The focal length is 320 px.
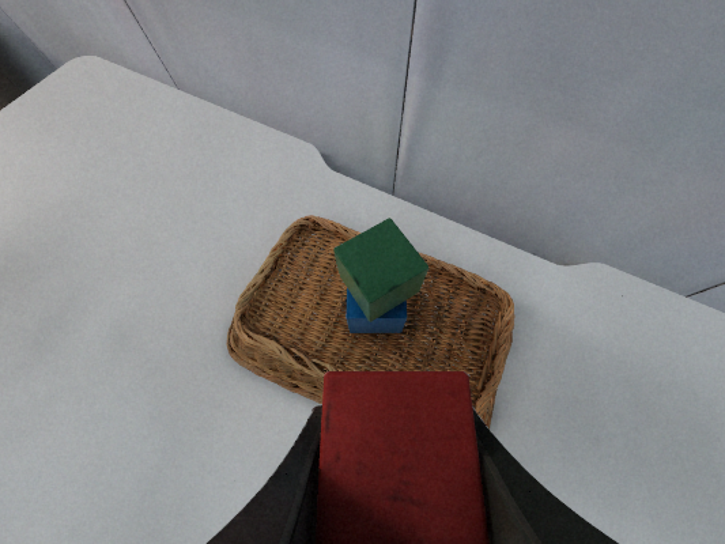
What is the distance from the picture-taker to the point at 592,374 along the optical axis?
13.57 inches

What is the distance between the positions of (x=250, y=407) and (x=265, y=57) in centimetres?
41.0

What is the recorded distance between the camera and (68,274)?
0.406 m

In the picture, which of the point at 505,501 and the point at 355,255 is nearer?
the point at 505,501

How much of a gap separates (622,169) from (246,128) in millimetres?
491

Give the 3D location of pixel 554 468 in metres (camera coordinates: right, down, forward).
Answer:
(0.191, 0.195, 0.311)

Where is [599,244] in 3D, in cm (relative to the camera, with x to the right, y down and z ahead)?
(29.1, -3.4, 38.1)

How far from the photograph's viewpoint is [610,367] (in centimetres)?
34.7

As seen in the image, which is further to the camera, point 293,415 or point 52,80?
point 52,80

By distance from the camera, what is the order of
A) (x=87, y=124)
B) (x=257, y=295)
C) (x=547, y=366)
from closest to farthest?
(x=257, y=295) < (x=547, y=366) < (x=87, y=124)

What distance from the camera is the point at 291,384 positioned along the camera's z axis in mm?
331

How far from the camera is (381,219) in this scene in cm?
43.0

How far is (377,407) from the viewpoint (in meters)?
0.103

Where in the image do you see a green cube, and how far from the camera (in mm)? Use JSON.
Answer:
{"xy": [381, 280], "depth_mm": 215}

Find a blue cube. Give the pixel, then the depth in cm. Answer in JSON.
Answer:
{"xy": [352, 316], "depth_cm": 25.7}

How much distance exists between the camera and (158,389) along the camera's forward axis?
349mm

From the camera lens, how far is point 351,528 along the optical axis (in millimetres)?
91

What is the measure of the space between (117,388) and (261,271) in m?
0.207

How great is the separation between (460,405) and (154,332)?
1.265 ft
